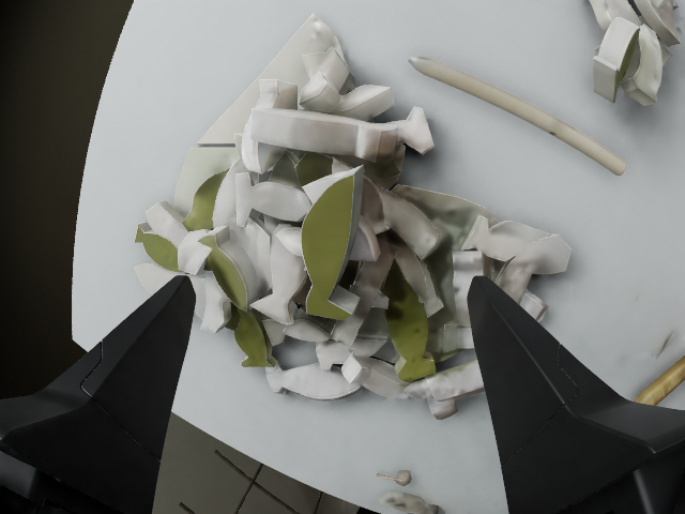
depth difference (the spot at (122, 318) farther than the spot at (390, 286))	5.6cm.
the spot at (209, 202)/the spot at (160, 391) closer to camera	The spot at (160, 391).
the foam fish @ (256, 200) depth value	15.2cm.
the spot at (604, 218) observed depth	15.1cm.
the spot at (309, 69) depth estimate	14.9cm.
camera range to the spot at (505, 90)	14.8cm.
